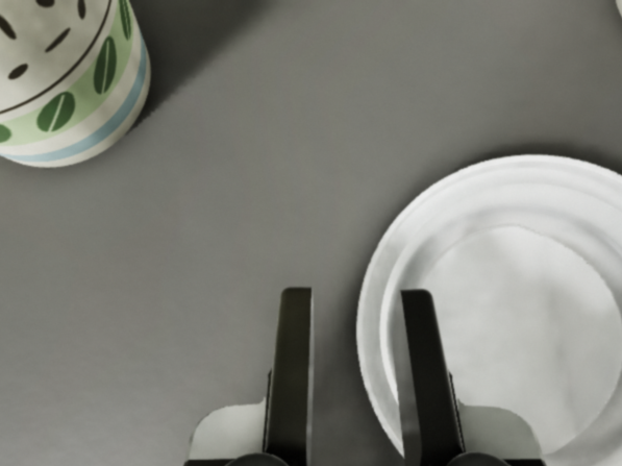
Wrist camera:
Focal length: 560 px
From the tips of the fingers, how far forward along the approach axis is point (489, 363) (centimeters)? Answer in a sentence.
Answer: The fingertips would draw level with point (489, 363) after a forward move of 1.5 centimeters.
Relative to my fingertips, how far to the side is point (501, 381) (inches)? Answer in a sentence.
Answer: The side offset from the fingertips to point (501, 381) works out to 1.6 inches to the right.
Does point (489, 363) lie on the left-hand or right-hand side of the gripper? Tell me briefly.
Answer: Relative to my fingers, point (489, 363) is on my right.
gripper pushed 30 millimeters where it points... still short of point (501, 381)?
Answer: no
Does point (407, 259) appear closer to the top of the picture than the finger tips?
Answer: Yes.
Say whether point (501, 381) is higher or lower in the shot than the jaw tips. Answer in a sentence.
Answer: In the shot, point (501, 381) appears lower than the jaw tips.
